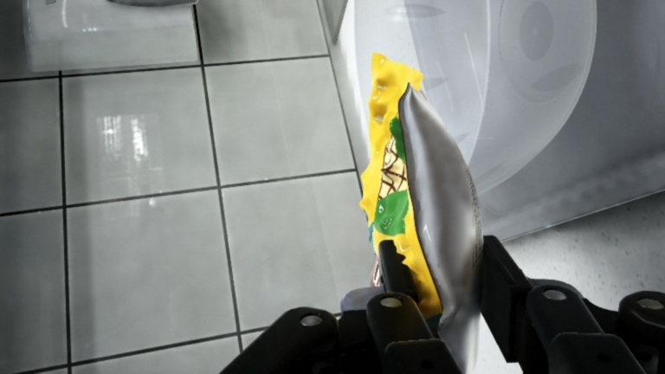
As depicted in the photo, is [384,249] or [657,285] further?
[657,285]

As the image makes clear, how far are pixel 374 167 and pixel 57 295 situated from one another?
580 mm

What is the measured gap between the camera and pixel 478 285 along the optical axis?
6.09 inches

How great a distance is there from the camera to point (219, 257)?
0.716 meters

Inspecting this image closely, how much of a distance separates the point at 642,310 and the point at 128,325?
654mm

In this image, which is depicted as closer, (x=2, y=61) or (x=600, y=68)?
(x=600, y=68)

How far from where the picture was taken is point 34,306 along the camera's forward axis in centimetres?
65.8

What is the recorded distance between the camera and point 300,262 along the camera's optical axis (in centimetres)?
73.0

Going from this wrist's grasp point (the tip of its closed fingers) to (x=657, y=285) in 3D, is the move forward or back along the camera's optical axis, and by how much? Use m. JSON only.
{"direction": "forward", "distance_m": 0.100}

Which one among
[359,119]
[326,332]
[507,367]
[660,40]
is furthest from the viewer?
[359,119]

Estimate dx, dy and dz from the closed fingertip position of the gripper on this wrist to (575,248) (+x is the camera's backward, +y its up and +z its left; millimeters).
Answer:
(-160, -14, -116)

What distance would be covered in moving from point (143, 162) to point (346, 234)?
11.84 inches

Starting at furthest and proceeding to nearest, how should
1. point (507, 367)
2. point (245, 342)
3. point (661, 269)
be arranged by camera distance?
point (245, 342)
point (507, 367)
point (661, 269)

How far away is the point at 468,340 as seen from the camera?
0.473 feet

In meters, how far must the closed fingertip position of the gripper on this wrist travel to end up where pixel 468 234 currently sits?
0.033

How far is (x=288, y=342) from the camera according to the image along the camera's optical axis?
0.111m

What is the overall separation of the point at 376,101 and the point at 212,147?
57.4 centimetres

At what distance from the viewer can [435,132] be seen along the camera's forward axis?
13.0 cm

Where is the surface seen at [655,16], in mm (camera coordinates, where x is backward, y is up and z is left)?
(-248, 79, -149)

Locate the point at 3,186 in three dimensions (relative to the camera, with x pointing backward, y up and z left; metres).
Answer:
(-0.706, 0.001, 0.433)

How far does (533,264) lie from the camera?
0.377 meters

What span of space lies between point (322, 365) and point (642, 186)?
20.1 cm

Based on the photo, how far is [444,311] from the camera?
13.4cm

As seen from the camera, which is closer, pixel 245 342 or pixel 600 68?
pixel 600 68

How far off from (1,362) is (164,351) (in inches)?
7.24

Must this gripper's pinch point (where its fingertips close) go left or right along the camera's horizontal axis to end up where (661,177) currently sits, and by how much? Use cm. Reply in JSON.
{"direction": "right", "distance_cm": 11.2}

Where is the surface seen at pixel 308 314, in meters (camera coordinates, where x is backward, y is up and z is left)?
(-0.122, -0.029, 0.005)
